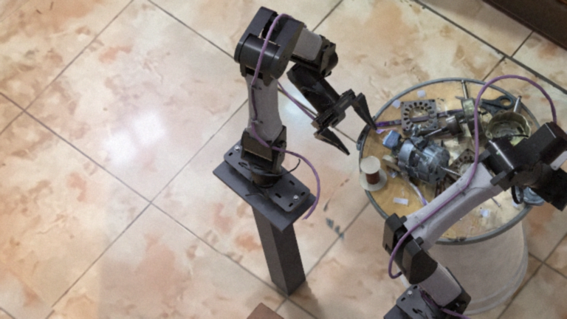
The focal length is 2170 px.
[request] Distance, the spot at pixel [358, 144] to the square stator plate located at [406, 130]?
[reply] about 0.3 ft
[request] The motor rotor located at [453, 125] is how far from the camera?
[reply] about 14.8 ft
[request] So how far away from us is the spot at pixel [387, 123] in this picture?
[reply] about 15.0 ft
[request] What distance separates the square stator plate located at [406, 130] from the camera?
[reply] about 14.9 ft
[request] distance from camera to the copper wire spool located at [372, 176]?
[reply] about 14.7 ft
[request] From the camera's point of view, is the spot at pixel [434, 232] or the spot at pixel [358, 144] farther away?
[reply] the spot at pixel [358, 144]
